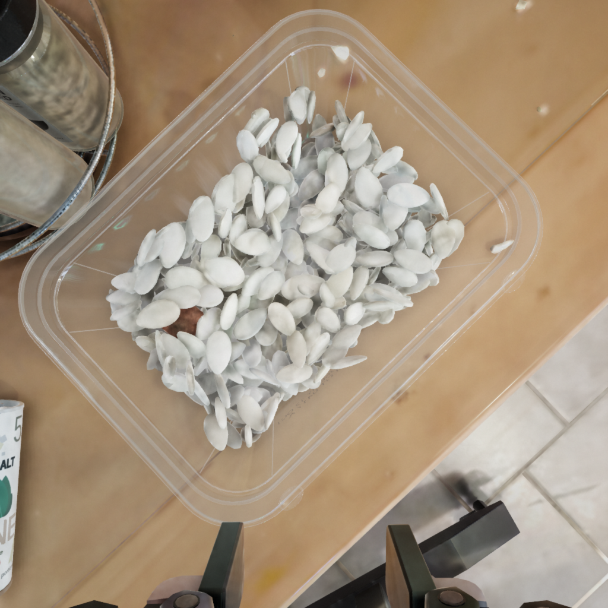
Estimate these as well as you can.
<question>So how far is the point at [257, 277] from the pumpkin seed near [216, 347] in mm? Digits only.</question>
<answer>38</answer>
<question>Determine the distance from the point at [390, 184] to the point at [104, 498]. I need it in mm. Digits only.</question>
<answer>222</answer>
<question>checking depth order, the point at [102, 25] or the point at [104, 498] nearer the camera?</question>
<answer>point at [102, 25]</answer>
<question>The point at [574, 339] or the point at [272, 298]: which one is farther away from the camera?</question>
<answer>point at [574, 339]</answer>
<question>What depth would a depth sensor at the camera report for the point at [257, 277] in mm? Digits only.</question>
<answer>223</answer>
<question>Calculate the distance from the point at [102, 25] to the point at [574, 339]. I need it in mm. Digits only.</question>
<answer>1183</answer>
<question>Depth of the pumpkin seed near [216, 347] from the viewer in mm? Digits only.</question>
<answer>215</answer>
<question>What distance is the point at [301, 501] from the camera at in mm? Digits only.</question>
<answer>247</answer>
